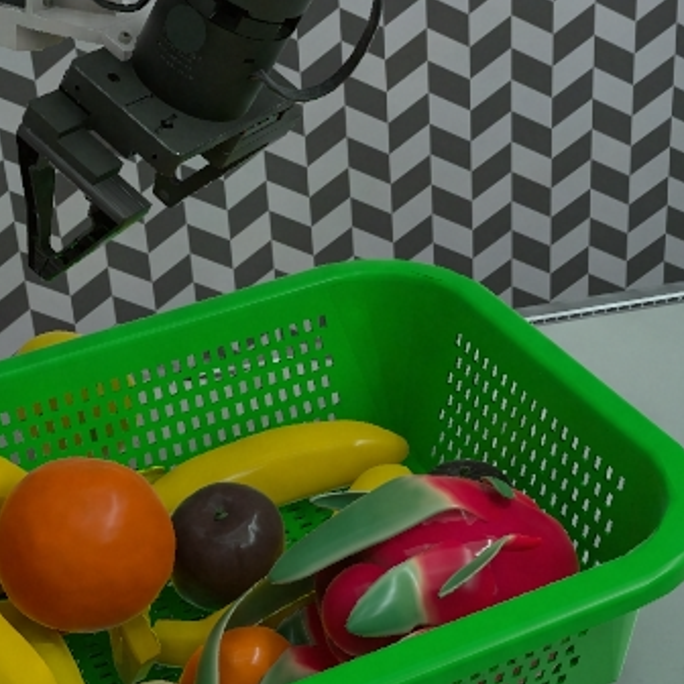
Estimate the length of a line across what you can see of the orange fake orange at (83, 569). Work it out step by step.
True span ≈ 6.9 cm
Opposite edges: (83, 458), (83, 633)
Span in pixels = 633 - 458 = 175 px
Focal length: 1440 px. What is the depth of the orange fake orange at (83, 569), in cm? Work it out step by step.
Depth = focal length * true span / span in pixels = 1440 * 6.9 / 175 = 56.8 cm
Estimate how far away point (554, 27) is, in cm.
84.2
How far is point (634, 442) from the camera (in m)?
0.577
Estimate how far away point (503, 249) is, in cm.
90.4
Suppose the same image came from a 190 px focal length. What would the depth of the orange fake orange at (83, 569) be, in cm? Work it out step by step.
Depth = focal length * true span / span in pixels = 190 * 6.9 / 175 = 7.5 cm
